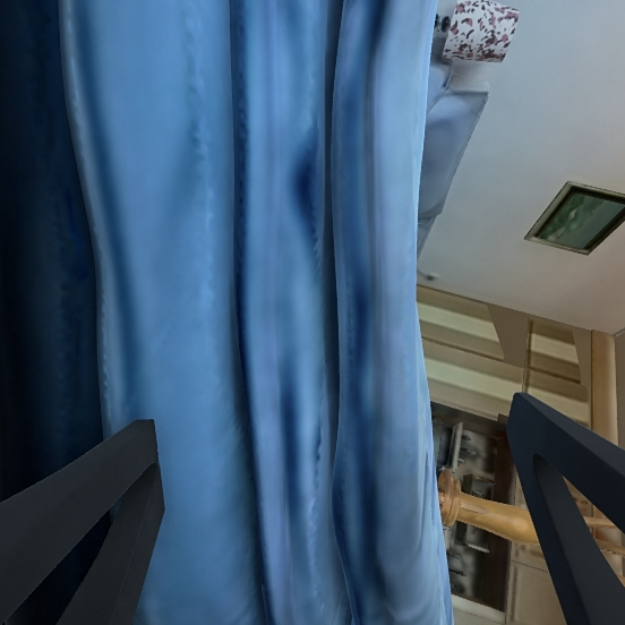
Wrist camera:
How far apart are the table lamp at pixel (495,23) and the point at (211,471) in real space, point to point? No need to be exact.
around 75 in

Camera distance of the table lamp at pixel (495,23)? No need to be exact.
around 58 in

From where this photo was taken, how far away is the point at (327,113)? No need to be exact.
around 4 in

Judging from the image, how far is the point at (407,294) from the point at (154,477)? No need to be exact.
around 3 in

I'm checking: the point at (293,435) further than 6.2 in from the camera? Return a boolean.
false

